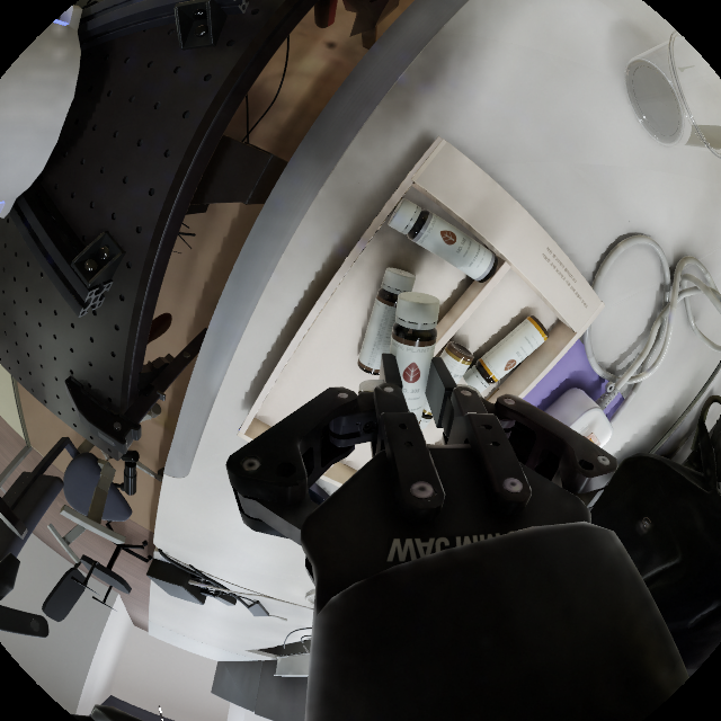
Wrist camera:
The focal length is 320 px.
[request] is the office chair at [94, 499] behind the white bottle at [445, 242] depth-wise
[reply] yes
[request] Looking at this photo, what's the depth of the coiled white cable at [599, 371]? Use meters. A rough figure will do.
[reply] approximately 0.25m
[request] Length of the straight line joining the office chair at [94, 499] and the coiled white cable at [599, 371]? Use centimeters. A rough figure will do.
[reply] approximately 133cm
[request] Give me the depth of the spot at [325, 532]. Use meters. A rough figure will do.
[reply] approximately 0.07m
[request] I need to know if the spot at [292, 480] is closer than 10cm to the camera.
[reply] yes
